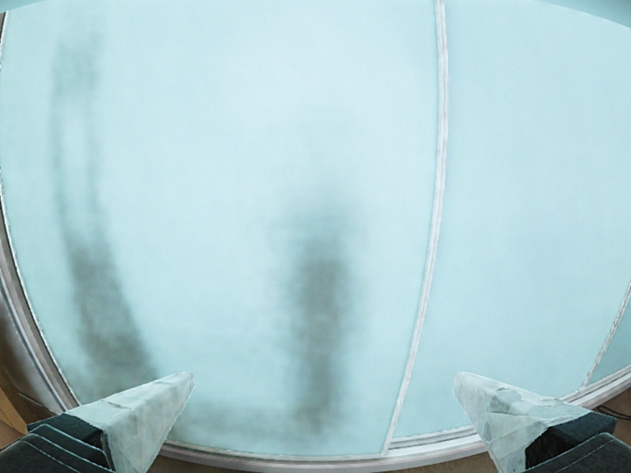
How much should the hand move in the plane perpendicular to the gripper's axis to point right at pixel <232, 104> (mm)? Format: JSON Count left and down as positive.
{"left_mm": 103, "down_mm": -233}
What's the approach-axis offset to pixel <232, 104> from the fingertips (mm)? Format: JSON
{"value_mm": 210}
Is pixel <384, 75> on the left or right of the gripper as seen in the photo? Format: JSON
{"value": "right"}
